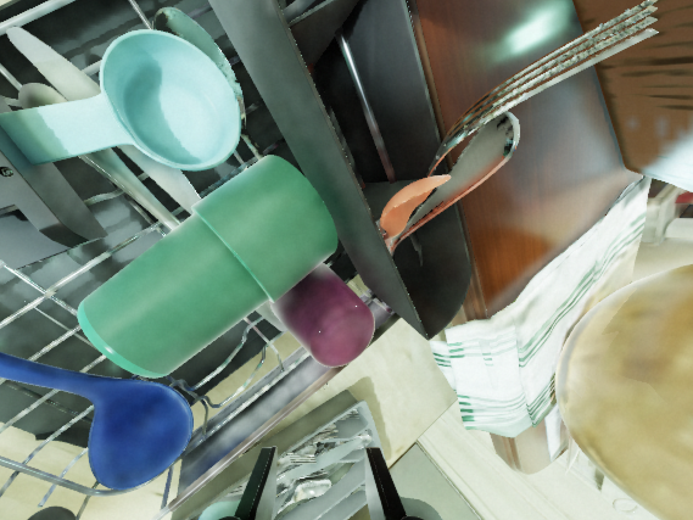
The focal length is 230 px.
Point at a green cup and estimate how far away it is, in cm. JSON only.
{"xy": [194, 301], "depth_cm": 12.4}
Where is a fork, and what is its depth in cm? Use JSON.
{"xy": [473, 119], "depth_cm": 9.2}
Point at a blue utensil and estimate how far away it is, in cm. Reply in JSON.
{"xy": [157, 437], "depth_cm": 21.3}
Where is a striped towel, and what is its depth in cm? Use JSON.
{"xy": [531, 341], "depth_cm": 23.5}
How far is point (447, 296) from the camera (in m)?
0.187
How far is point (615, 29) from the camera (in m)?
0.065
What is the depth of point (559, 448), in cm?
44.1
